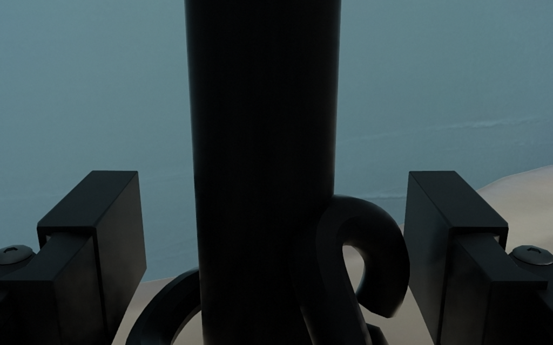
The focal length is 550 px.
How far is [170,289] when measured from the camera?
84mm

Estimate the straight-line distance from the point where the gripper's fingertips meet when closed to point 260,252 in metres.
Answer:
0.021

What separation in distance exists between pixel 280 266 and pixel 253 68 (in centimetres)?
2.4

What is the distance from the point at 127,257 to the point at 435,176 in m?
0.048

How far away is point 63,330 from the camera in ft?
0.192

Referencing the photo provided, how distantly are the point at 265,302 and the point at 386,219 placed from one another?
0.75 inches

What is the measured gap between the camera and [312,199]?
0.211 ft

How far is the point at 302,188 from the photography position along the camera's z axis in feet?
0.206

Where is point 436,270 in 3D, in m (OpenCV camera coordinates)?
(0.021, 0.013, 0.072)

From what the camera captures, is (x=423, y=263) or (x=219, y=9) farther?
(x=423, y=263)

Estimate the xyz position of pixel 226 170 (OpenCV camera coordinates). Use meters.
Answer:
(-0.006, 0.000, 0.062)

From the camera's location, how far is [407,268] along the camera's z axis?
0.076 meters

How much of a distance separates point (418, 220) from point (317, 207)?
22 millimetres

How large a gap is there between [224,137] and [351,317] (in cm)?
2.5

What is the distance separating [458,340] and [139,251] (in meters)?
0.050

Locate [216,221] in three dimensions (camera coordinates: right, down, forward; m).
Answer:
(-0.007, 0.006, 0.065)

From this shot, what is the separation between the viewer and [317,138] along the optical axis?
6.2cm

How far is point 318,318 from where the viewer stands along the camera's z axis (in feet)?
0.200

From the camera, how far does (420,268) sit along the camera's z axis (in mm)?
80

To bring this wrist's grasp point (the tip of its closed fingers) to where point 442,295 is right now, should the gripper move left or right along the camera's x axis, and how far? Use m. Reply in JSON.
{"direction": "right", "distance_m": 0.022}

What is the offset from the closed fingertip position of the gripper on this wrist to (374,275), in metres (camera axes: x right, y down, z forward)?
(0.014, 0.005, -0.010)

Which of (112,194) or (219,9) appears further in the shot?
(112,194)

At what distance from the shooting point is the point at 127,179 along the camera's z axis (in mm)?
82
